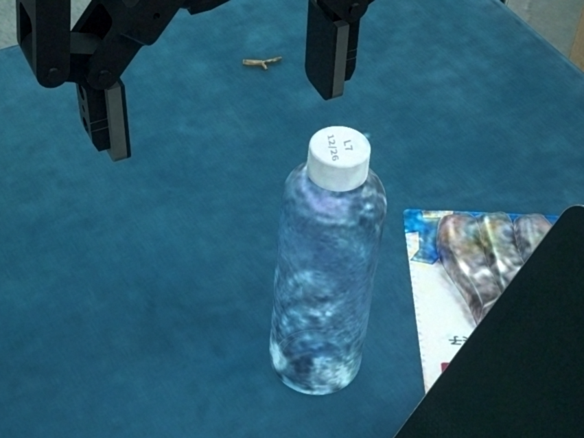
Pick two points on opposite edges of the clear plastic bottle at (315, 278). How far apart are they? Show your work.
Physical size ~ 5.6 cm
Endpoints: (274, 273), (373, 285)
Apparent size = sqrt((373 - 274)**2 + (285 - 273)**2) = 100 px
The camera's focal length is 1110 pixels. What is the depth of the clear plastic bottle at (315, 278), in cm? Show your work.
Depth = focal length * physical size / apparent size = 1110 * 5.6 / 100 = 62.2 cm
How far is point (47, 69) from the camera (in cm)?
38.1
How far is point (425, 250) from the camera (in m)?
0.762
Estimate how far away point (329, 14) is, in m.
0.428
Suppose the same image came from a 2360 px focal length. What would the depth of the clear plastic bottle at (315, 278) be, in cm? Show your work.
Depth = focal length * physical size / apparent size = 2360 * 5.6 / 100 = 132.2 cm
